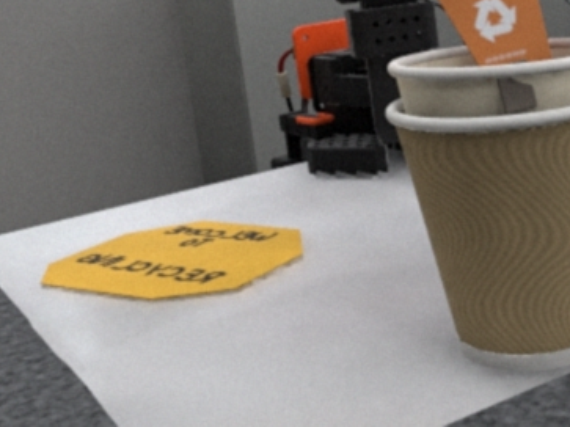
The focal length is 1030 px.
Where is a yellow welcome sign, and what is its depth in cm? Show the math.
Pixel: (129, 262)
Edges: (44, 275), (301, 245)
Size in pixels = sqrt((301 - 44)^2 + (275 - 245)^2) = 259 px
Real size ≈ 12.7 cm
Distance = focal length * real size / size in pixels = 1030 * 12.7 / 259 = 50.5 cm
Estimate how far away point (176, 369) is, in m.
0.38
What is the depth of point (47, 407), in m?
0.31
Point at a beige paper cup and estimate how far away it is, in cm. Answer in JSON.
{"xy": [523, 299], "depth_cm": 33.1}
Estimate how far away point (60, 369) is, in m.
0.34
